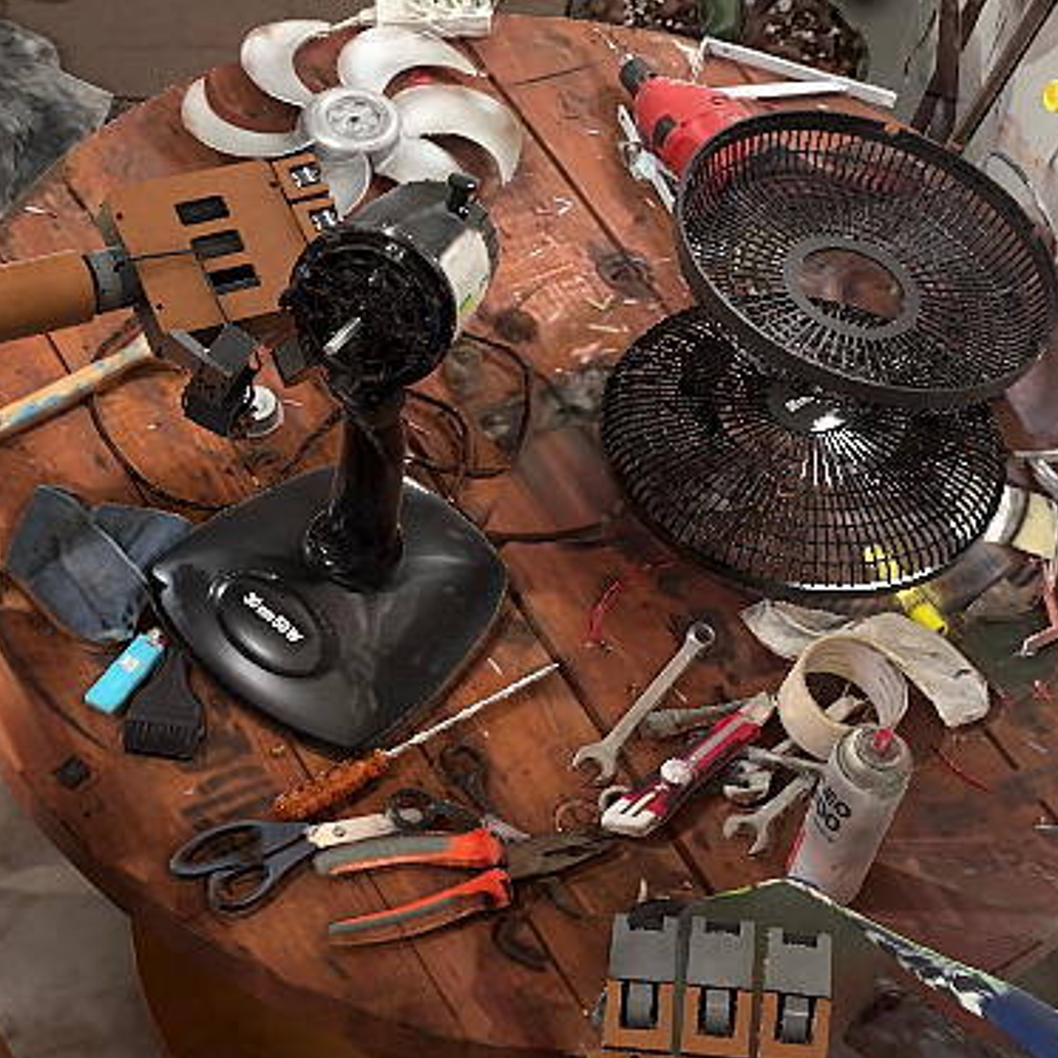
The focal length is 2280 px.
How much is the width of the blue cloth at x=63, y=563?

0.11 meters

How far from the camera would you say the small scissors at x=469, y=789 is?

1.59 meters

What's the distance to the pliers from the camera position?

1.54 meters

